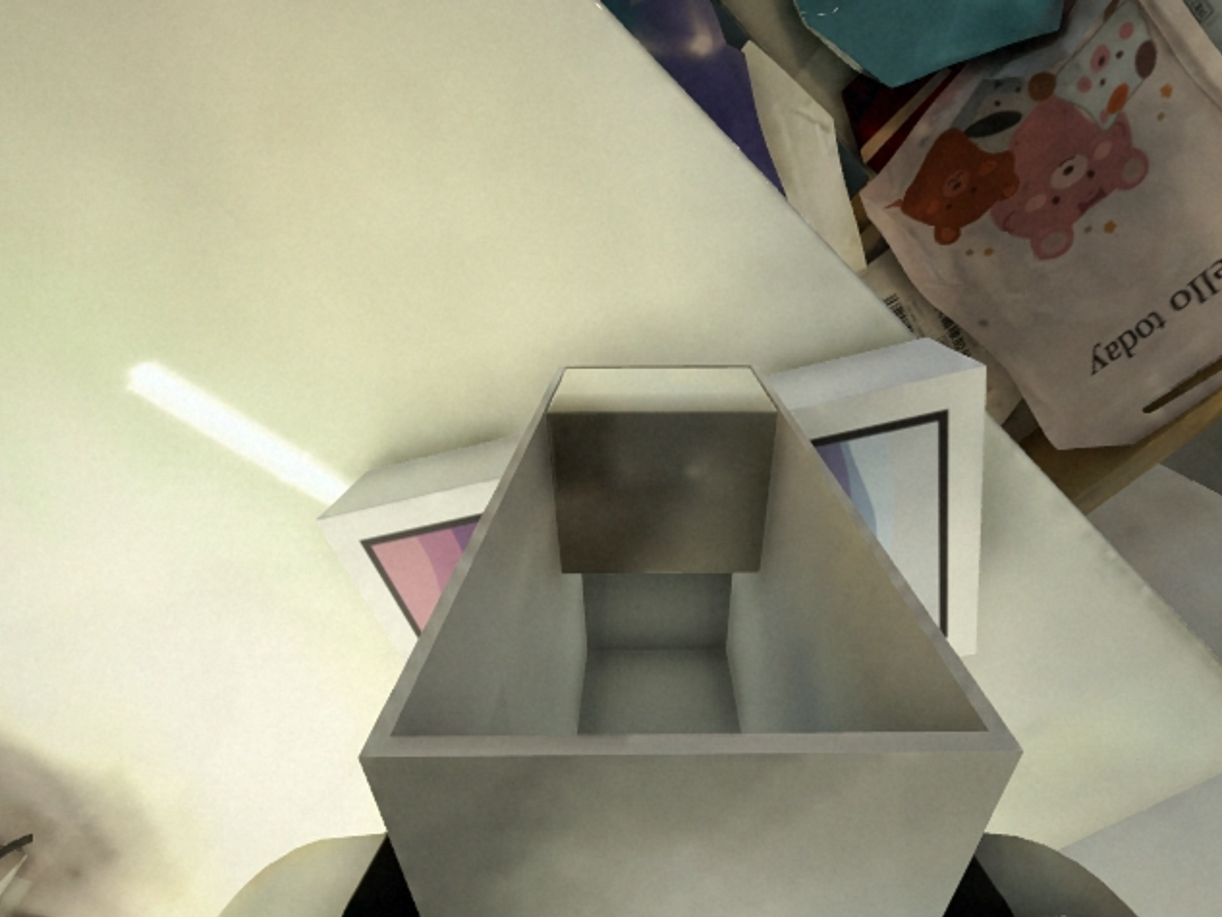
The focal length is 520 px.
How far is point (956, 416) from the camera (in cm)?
12.9
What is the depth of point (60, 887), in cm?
27.9
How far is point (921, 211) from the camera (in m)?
0.26
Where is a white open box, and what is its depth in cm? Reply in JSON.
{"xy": [678, 611], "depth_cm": 12.3}
